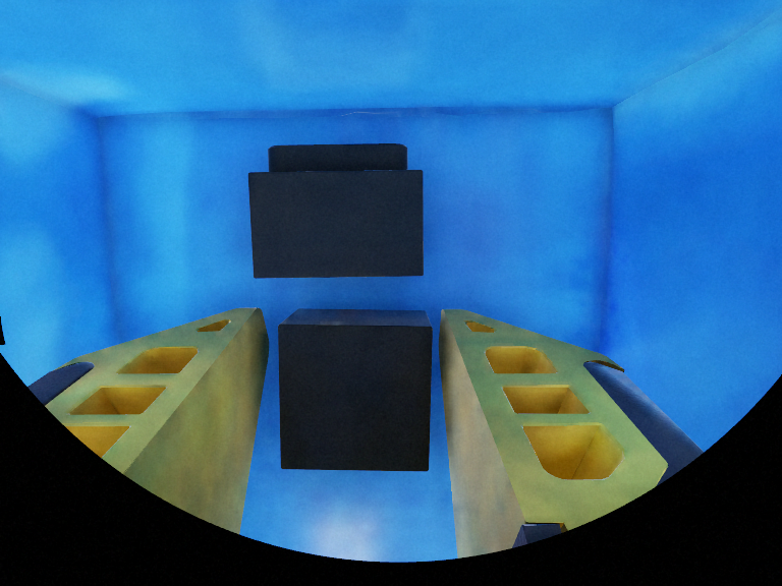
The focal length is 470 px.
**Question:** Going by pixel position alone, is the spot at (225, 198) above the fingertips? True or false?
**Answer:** True.

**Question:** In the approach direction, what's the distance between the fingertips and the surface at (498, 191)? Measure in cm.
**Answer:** Around 2.5 cm forward.

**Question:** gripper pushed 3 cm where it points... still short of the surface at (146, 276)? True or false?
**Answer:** False.

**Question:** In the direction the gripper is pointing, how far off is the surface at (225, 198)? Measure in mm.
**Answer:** I'd say 25 mm.

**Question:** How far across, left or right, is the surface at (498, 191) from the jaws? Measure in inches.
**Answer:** Maybe 1.4 in right.

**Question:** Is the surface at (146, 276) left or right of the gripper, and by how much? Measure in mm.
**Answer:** About 53 mm left, I think.

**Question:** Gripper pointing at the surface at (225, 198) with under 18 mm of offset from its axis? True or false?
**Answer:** False.

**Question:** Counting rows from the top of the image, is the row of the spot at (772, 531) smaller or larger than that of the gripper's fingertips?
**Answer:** The row number is larger for the spot at (772, 531).

